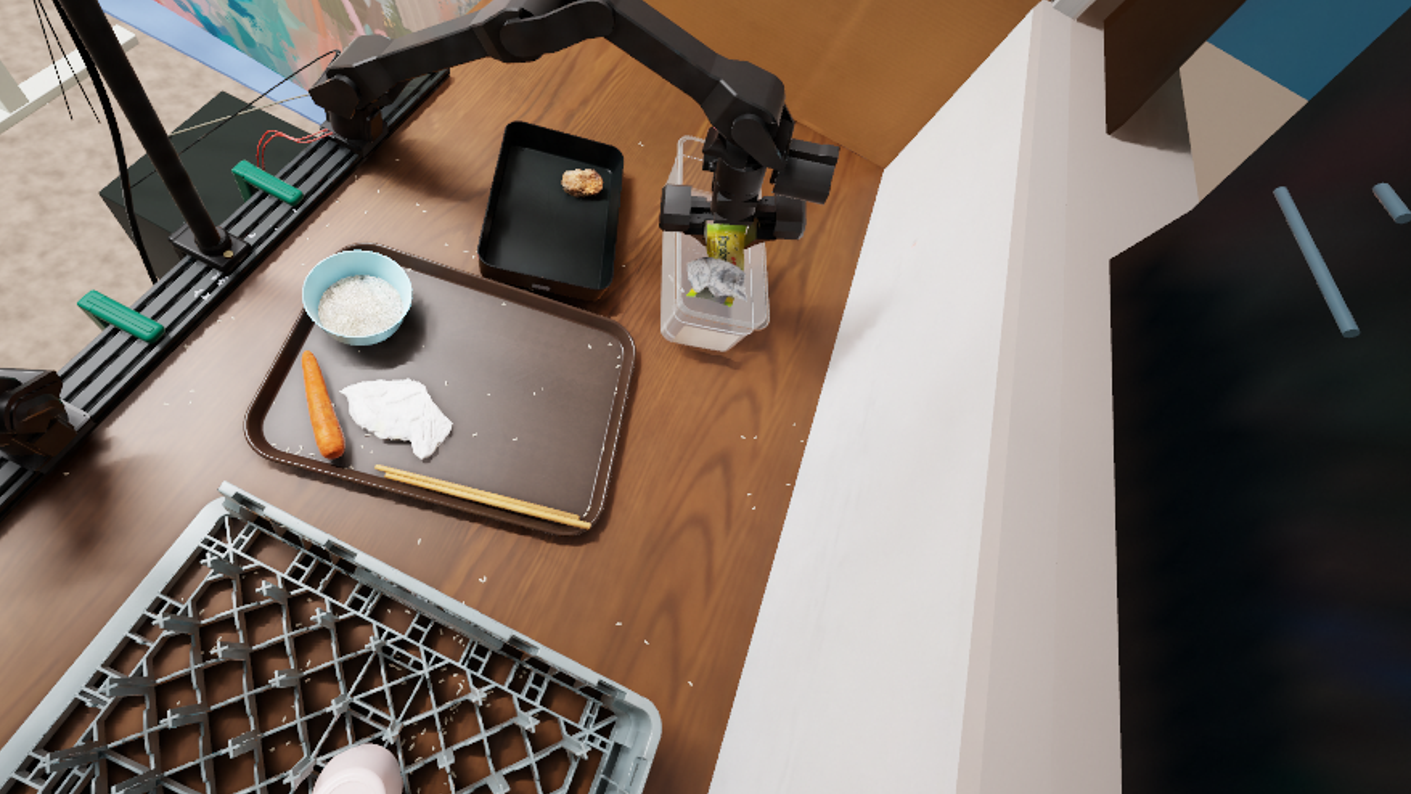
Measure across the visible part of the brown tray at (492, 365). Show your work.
Actual span ≈ 41.3 cm
Opposite edges: (284, 342), (620, 430)
Span in the image = √((620 - 284)² + (430 - 342)²) = 347 px
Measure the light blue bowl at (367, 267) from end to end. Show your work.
Actual span ≈ 12.4 cm
Opposite edges: (314, 267), (400, 324)
Span in the image = √((400 - 314)² + (324 - 267)²) = 103 px
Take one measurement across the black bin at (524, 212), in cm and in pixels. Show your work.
Actual span ≈ 18.7 cm
Opposite edges: (488, 196), (617, 226)
Span in the image = √((617 - 488)² + (226 - 196)²) = 132 px
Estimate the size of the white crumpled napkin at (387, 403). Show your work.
Actual span ≈ 12.6 cm
Opposite edges: (350, 385), (448, 434)
Span in the image = √((448 - 350)² + (434 - 385)²) = 110 px
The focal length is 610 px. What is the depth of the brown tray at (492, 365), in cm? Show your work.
Depth = focal length × actual span / span in the image = 610 × 41.3 / 347 = 72.6 cm
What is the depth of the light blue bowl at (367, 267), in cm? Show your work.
Depth = focal length × actual span / span in the image = 610 × 12.4 / 103 = 73.4 cm
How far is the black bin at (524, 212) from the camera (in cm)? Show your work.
Depth = focal length × actual span / span in the image = 610 × 18.7 / 132 = 86.4 cm
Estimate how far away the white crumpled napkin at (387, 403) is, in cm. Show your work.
Depth = focal length × actual span / span in the image = 610 × 12.6 / 110 = 69.9 cm
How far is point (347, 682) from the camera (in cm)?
60.0
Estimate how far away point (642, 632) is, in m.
0.698
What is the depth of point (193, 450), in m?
0.651
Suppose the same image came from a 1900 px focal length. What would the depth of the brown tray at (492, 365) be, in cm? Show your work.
Depth = focal length × actual span / span in the image = 1900 × 41.3 / 347 = 226.1 cm
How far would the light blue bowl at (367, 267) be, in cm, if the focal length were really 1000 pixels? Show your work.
Depth = focal length × actual span / span in the image = 1000 × 12.4 / 103 = 120.4 cm
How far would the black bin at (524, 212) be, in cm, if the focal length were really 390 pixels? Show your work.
Depth = focal length × actual span / span in the image = 390 × 18.7 / 132 = 55.2 cm
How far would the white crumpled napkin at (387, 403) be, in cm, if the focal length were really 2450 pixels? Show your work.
Depth = focal length × actual span / span in the image = 2450 × 12.6 / 110 = 280.6 cm
